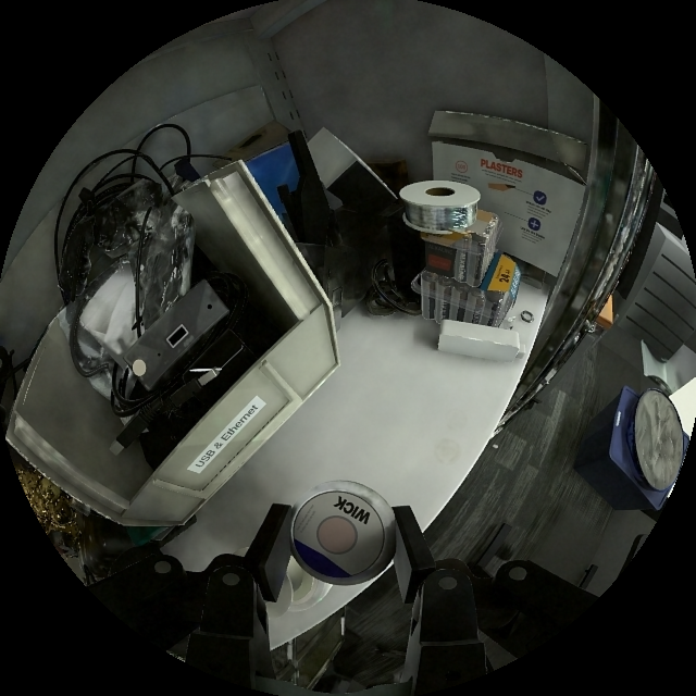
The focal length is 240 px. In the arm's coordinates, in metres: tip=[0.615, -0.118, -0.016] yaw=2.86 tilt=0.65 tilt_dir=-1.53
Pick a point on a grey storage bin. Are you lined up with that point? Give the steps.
Grey storage bin: at (306, 321)
Spot straight below the gripper: (370, 511)
Gap right in the picture ≈ -0.019 m
Gap up in the picture ≈ 0.102 m
Picture right, in the arm's axes = (cos(yaw), sin(yaw)) = (cos(2.86), sin(2.86)) = (-0.961, 0.278)
Picture up, in the arm's axes = (-sin(yaw), cos(yaw)) = (-0.278, -0.961)
Move = gap right × picture right + gap up × picture up = -0.019 × (-0.961, 0.278) + 0.102 × (-0.278, -0.961) = (-0.010, -0.103) m
Target = tip + move = (0.615, -0.118) + (-0.010, -0.103) = (0.605, -0.221) m
Distance to move = √((-0.010)² + (-0.103)²) = 0.103 m
Lined up (within 0.02 m)? 0.103 ≥ 0.02, so no
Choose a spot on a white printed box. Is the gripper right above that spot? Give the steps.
White printed box: at (543, 212)
Spot straight below the gripper: (370, 511)
Gap right in the picture ≈ 0.185 m
Gap up in the picture ≈ 0.189 m
Picture right, in the arm's axes = (cos(yaw), sin(yaw)) = (cos(2.86), sin(2.86)) = (-0.961, 0.278)
Picture up, in the arm's axes = (-sin(yaw), cos(yaw)) = (-0.278, -0.961)
Move = gap right × picture right + gap up × picture up = 0.185 × (-0.961, 0.278) + 0.189 × (-0.278, -0.961) = (-0.230, -0.130) m
Target = tip + move = (0.615, -0.118) + (-0.230, -0.130) = (0.385, -0.248) m
Distance to move = √((-0.230)² + (-0.130)²) = 0.264 m
Lined up (within 0.02 m)? 0.264 ≥ 0.02, so no
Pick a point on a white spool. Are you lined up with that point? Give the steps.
White spool: at (423, 207)
Spot straight below the gripper: (370, 511)
Gap right in the picture ≈ 0.063 m
Gap up in the picture ≈ 0.164 m
Picture right, in the arm's axes = (cos(yaw), sin(yaw)) = (cos(2.86), sin(2.86)) = (-0.961, 0.278)
Picture up, in the arm's axes = (-sin(yaw), cos(yaw)) = (-0.278, -0.961)
Move = gap right × picture right + gap up × picture up = 0.063 × (-0.961, 0.278) + 0.164 × (-0.278, -0.961) = (-0.106, -0.140) m
Target = tip + move = (0.615, -0.118) + (-0.106, -0.140) = (0.509, -0.258) m
Distance to move = √((-0.106)² + (-0.140)²) = 0.176 m
Lined up (within 0.02 m)? 0.176 ≥ 0.02, so no
